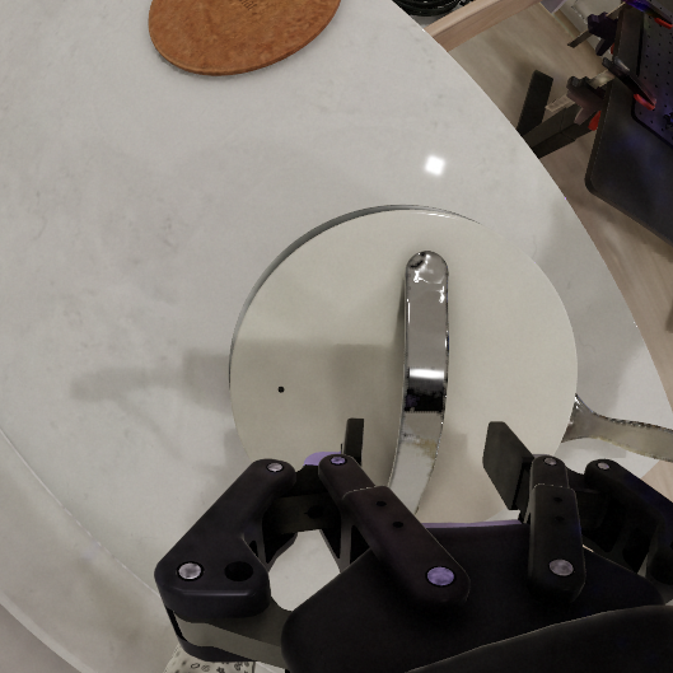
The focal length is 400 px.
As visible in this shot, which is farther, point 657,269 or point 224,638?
point 657,269

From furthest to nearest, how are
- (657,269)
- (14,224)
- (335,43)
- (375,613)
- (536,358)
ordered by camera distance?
(657,269), (14,224), (335,43), (536,358), (375,613)

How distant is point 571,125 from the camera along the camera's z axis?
27.50 inches

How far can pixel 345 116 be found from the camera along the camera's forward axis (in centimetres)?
28.9

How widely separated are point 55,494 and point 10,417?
4.29 inches

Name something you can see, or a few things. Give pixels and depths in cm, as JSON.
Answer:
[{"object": "white pot", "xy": [646, 442], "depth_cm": 21.5}, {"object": "brown round trivet", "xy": [235, 15], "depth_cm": 26.2}]

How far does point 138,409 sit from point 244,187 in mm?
228

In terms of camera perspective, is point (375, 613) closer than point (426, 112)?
Yes

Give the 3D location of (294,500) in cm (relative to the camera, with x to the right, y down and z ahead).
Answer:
(-1.3, 4.7, 10.8)

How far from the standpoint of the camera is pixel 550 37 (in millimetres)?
1020

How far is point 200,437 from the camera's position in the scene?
35.1 centimetres

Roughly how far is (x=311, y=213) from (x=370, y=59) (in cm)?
14.5

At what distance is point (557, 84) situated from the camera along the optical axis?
1062 millimetres

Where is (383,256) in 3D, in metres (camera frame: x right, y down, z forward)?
(0.024, -0.042, 0.203)

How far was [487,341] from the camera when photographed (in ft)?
0.686

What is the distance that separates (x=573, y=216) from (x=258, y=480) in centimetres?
33.1

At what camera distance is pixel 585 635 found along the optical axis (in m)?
0.027

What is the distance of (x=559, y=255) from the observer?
0.302 m
